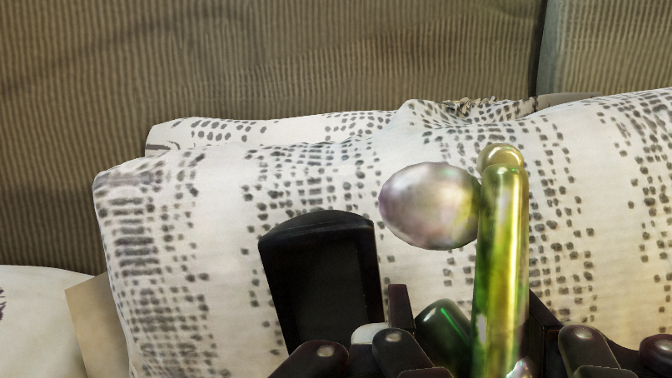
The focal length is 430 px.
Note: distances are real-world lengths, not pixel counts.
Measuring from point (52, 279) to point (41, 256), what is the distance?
0.203 ft

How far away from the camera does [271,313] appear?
272mm

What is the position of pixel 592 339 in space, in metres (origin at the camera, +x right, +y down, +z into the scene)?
(0.067, 0.039, 0.109)

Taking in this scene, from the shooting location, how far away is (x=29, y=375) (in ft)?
1.089

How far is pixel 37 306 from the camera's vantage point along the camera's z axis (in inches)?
15.01

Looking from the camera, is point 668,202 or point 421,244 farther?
point 668,202

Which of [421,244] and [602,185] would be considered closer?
[421,244]

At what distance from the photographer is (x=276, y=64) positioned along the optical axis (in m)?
0.415

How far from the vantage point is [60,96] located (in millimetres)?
426

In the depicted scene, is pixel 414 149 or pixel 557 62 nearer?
pixel 414 149

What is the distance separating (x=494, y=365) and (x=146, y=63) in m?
0.405

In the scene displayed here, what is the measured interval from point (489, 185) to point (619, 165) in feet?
0.592

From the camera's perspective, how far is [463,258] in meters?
0.251

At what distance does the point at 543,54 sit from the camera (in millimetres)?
411

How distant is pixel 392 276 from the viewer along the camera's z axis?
0.841 feet

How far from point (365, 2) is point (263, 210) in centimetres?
23.7

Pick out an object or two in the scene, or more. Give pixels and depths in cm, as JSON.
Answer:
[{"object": "shiny toy", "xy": [423, 217], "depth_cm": 13.8}]

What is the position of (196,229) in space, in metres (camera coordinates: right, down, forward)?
(-0.086, 0.025, 0.278)
